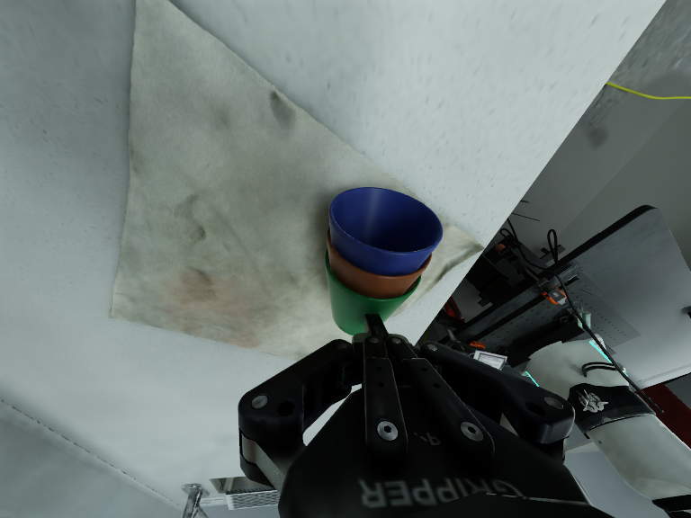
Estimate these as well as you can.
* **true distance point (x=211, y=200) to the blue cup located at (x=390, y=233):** 147 millimeters
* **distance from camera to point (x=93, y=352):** 278 millimeters
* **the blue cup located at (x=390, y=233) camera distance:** 191 millimeters
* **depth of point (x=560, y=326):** 537 millimeters
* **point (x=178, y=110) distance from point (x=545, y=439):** 237 millimeters
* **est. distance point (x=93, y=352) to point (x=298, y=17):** 426 millimeters
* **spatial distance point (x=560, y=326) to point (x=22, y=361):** 989 millimeters
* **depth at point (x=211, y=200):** 166 millimeters
